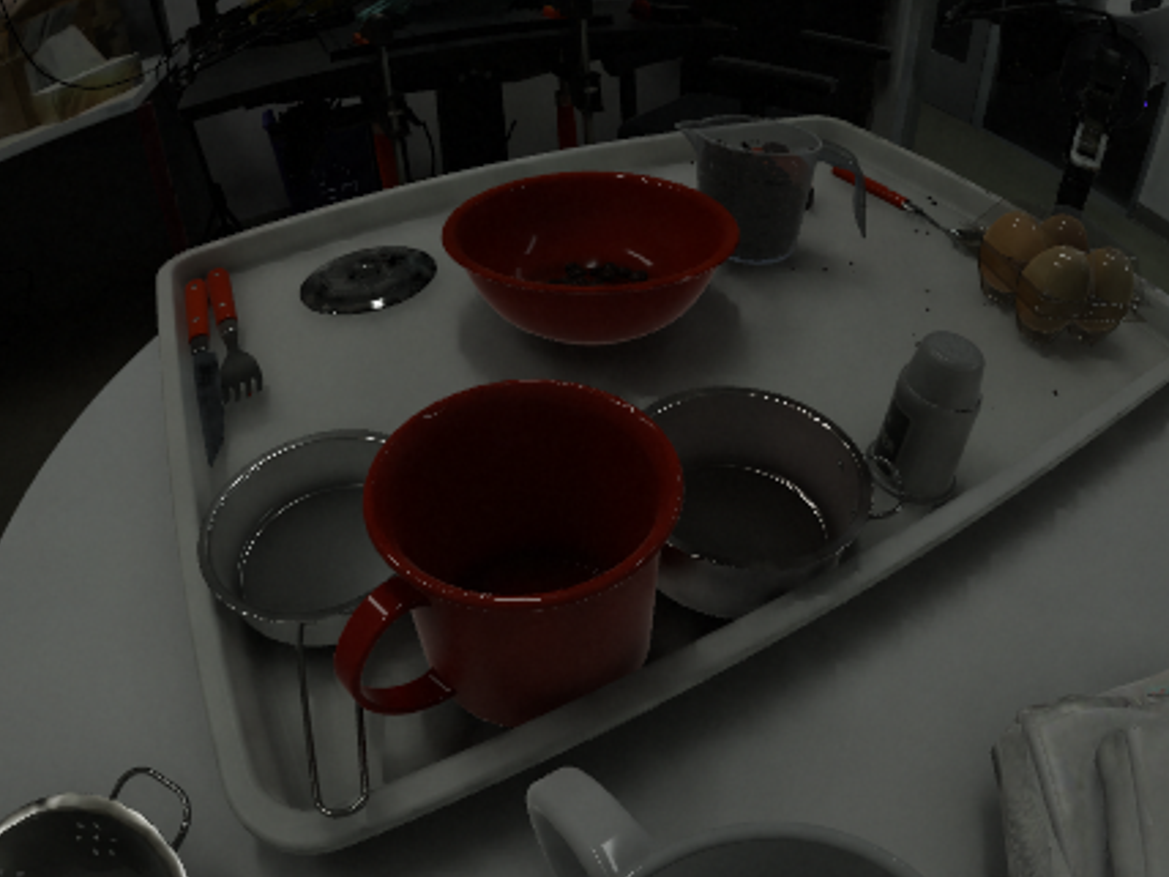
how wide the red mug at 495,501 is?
approximately 8.2 cm
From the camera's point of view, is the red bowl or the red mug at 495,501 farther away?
the red bowl
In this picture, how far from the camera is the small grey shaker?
approximately 27.8 cm
